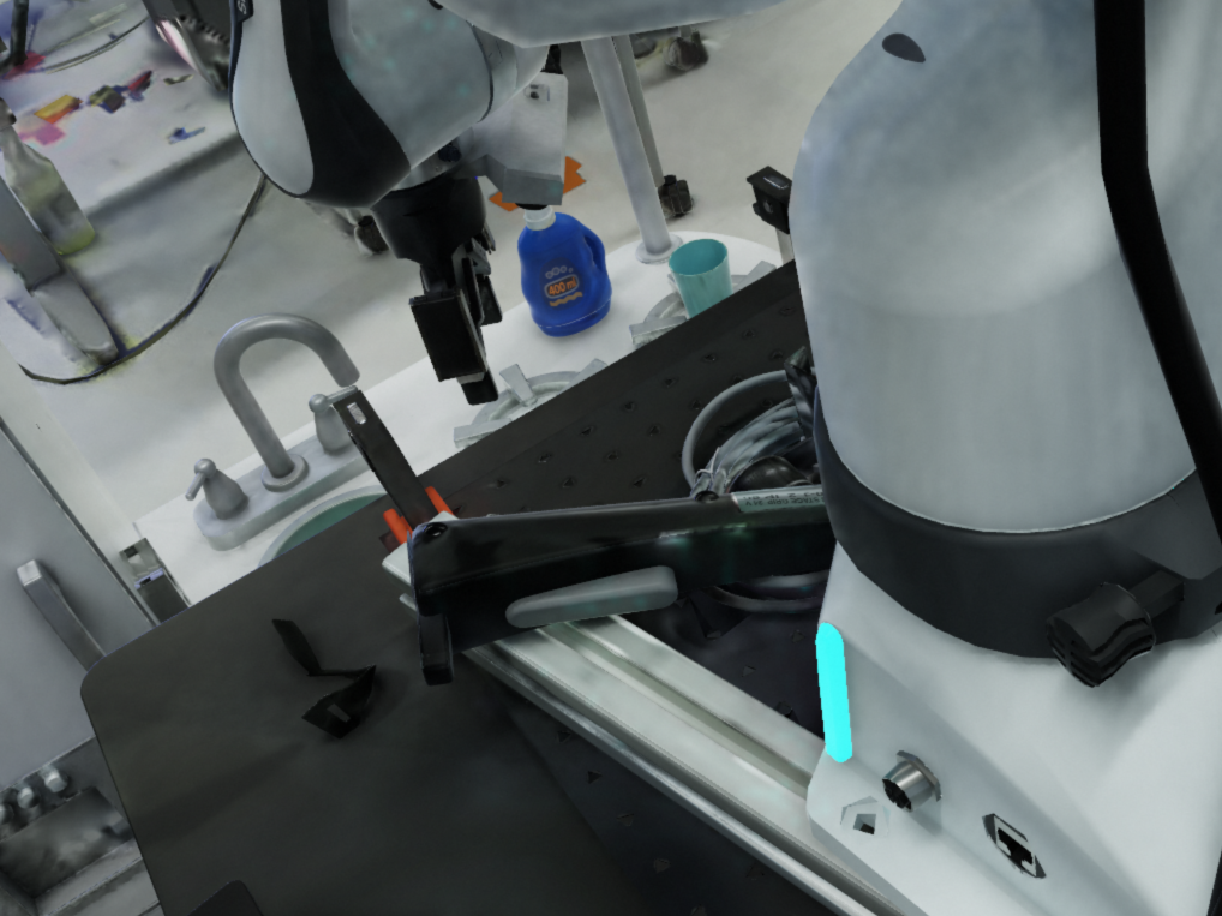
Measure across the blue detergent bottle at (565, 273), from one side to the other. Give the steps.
Actual span ~ 7.4 cm
Edges: (521, 281), (606, 266)
Span in pixels = sqrt((606 - 521)**2 + (281 - 266)**2) = 86 px
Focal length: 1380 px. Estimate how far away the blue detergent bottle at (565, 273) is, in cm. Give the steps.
Depth = focal length * actual span / span in pixels = 1380 * 7.4 / 86 = 118.7 cm
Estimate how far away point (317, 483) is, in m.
1.110
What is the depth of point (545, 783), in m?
0.564
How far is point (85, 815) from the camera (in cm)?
92.3
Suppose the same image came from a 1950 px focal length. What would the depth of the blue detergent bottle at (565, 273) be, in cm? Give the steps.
Depth = focal length * actual span / span in pixels = 1950 * 7.4 / 86 = 167.8 cm
